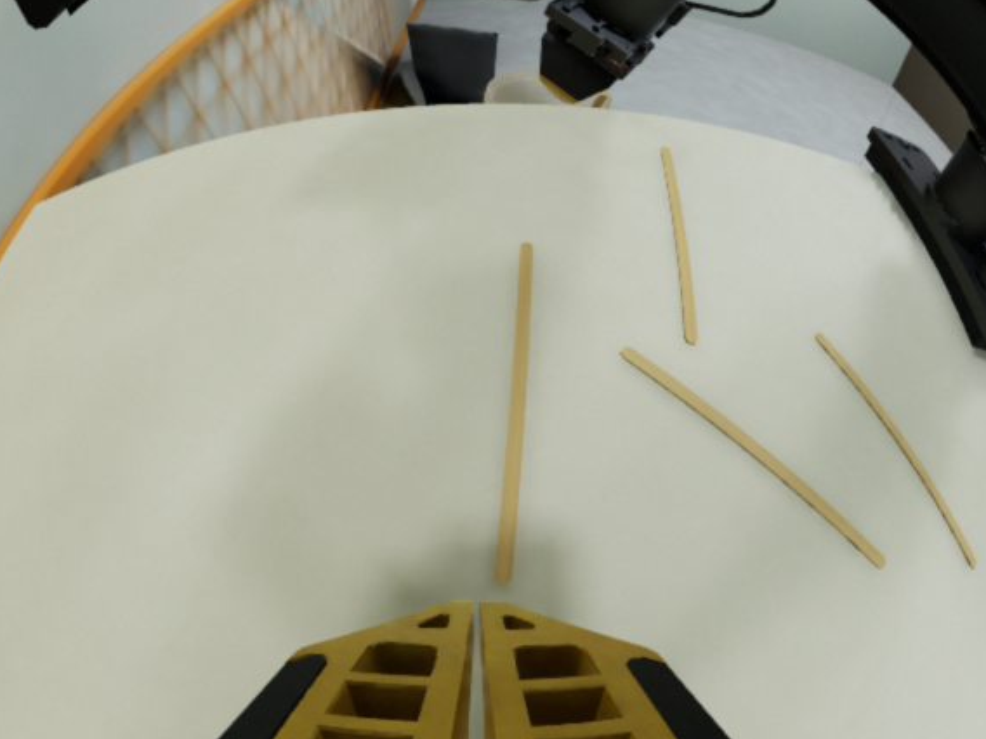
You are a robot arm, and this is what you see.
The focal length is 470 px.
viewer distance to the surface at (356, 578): 14.5 cm
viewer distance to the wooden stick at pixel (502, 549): 14.4 cm
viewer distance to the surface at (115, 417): 17.6 cm
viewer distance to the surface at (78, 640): 13.8 cm
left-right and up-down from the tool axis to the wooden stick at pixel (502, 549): 0.9 cm right, 2.0 cm down
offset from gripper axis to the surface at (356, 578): 3.8 cm left, 3.0 cm down
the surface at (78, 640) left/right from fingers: 16.3 cm left
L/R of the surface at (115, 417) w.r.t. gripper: Left
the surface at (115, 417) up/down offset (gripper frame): 0.8 cm up
